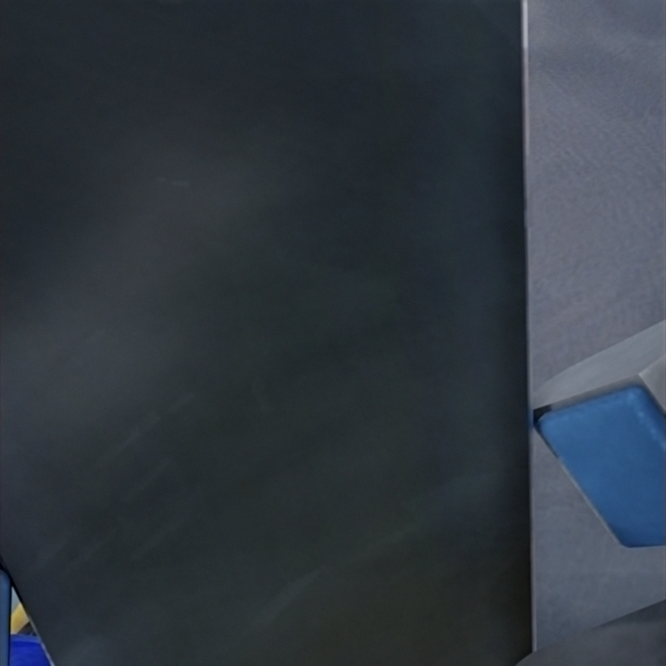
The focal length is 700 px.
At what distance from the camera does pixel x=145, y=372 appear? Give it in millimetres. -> 84 mm.
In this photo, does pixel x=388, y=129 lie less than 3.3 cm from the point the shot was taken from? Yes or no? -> No.
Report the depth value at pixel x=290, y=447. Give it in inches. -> 3.6 in.
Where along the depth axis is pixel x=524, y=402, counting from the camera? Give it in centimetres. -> 9.4 cm.
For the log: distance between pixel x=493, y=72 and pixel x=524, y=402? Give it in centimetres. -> 4.3 cm.
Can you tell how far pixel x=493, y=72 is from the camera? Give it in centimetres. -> 7.5 cm.
